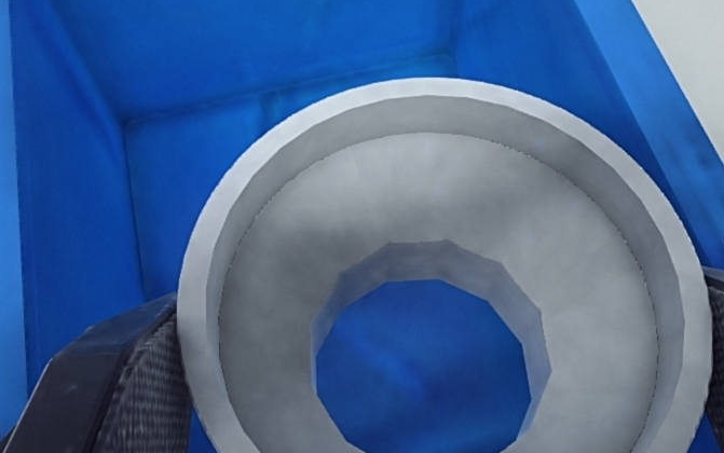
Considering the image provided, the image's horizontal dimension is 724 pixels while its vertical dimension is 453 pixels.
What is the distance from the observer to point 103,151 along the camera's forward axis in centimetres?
18.3

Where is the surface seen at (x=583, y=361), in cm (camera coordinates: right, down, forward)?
(3.1, 1.9, 10.6)

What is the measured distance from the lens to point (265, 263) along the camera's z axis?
0.107m

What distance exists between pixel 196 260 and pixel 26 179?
0.159ft

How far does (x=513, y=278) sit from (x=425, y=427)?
0.072 meters

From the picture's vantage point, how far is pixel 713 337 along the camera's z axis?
91 mm

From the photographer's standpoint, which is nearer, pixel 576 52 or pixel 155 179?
pixel 576 52

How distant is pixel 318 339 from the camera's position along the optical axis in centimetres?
12.4

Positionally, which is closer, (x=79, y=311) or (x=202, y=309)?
(x=202, y=309)

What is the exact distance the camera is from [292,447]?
0.096 m

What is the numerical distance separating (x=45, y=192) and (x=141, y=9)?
0.216ft

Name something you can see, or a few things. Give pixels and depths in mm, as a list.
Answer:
- funnel (296, 251): 111 mm

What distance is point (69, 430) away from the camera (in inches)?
2.54

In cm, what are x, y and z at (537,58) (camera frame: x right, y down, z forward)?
(3.8, -3.6, 15.8)

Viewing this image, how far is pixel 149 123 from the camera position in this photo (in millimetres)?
213

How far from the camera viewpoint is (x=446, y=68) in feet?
0.724

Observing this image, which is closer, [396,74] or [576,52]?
[576,52]

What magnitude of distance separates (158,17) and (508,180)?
0.110m
